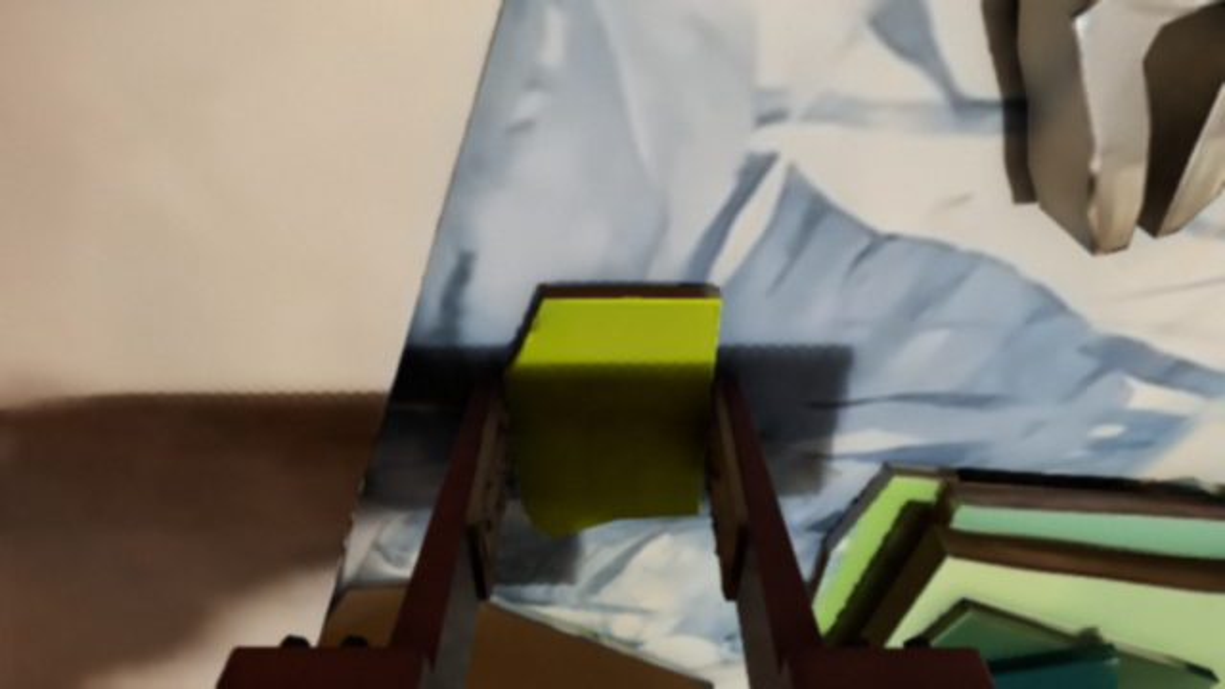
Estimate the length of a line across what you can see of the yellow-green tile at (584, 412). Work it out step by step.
Physical size: about 4.2 cm
Endpoints: (507, 412), (707, 412)
Size in pixels = 707 - 507 = 200 px
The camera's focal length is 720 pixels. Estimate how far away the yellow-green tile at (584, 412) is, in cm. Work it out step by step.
Distance = focal length * physical size / size in pixels = 720 * 4.2 / 200 = 15.1 cm
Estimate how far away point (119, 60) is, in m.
0.10
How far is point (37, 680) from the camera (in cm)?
19.5
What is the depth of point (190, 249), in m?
0.12
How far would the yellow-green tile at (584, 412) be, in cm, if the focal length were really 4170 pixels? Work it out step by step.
Distance = focal length * physical size / size in pixels = 4170 * 4.2 / 200 = 87.6 cm
